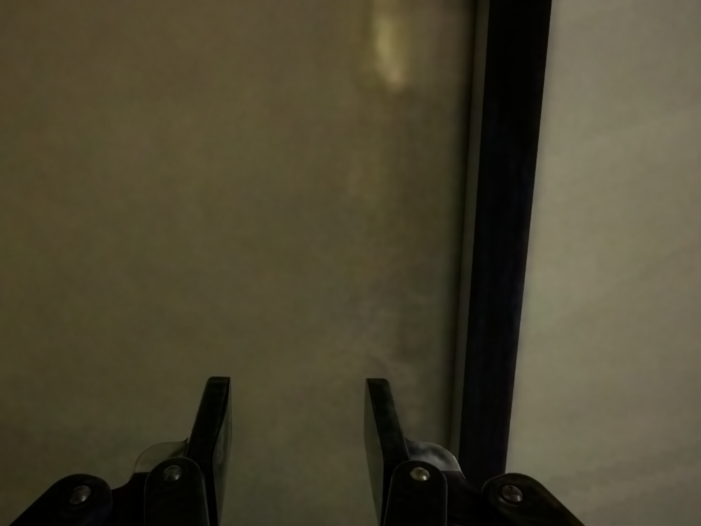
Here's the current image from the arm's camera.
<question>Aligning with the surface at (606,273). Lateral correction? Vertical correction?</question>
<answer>Right: 11.0 cm / up: 2.7 cm.</answer>
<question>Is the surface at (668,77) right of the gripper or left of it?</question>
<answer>Right.</answer>
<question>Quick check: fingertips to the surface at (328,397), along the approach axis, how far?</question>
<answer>About 5.8 cm.</answer>
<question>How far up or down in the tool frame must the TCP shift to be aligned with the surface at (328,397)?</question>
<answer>Down: 3.9 cm.</answer>
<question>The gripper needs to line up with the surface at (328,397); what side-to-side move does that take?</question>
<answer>Right: 1.2 cm.</answer>
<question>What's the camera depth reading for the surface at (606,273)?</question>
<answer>About 19.4 cm.</answer>
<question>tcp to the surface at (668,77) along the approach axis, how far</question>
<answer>About 3.5 cm.</answer>
